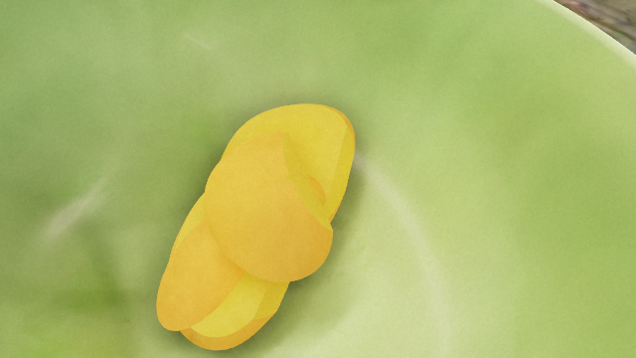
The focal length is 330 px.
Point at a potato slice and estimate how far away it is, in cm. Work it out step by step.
Position in the image: (242, 210)
Endpoints: (213, 237), (314, 191)
Apparent size = sqrt((314 - 213)^2 + (237 - 191)^2) = 111 px
Actual size: about 2.9 cm
Depth = focal length * actual size / apparent size = 330 * 2.9 / 111 = 8.6 cm
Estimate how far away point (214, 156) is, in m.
0.12
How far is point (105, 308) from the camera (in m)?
0.09
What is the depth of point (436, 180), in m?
0.09
